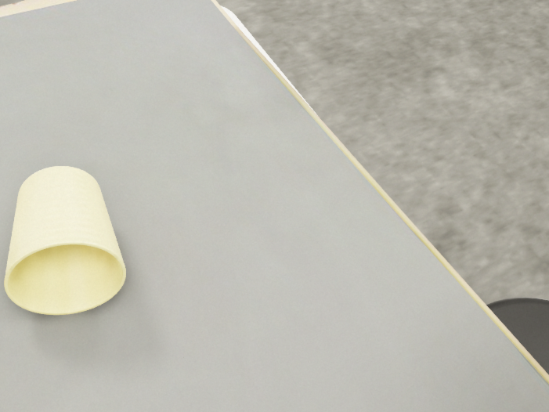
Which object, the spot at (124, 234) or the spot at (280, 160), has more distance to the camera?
Between the spot at (124, 234) and the spot at (280, 160), the more distant from the lens is the spot at (280, 160).

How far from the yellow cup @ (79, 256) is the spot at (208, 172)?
Between the spot at (208, 172) and the yellow cup @ (79, 256), the distance is 13.4 cm.

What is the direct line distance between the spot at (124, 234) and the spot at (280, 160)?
The distance from the spot at (124, 234) to the spot at (280, 160) is 15.7 cm.

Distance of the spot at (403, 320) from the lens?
The spot at (403, 320) has a depth from the camera of 52.3 cm.

